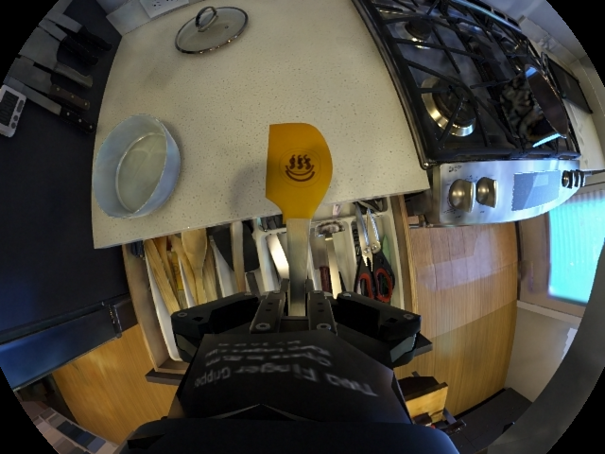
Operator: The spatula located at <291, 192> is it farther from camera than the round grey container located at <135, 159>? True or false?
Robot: False
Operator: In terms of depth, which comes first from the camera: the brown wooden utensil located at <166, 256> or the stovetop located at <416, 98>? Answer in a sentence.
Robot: Of the brown wooden utensil located at <166, 256> and the stovetop located at <416, 98>, the one in front from the camera's view is the stovetop.
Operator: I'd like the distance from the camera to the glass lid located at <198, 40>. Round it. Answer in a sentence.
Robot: The estimated depth of the glass lid located at <198, 40> from the camera is 34 centimeters.
